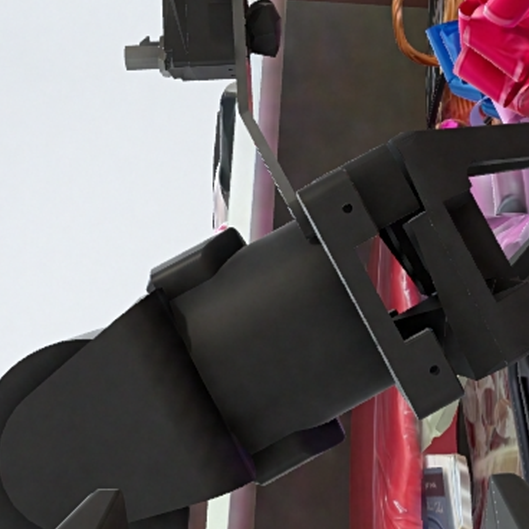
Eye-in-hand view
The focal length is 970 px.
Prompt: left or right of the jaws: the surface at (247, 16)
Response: Left.

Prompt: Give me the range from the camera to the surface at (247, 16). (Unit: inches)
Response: 11.3in.

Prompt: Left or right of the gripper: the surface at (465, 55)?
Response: Right.

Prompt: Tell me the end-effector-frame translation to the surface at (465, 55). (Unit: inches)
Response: Right: 3.0in, down: 2.3in and forward: 14.0in.

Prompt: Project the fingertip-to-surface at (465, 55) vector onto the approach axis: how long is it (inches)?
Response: 14.0in.

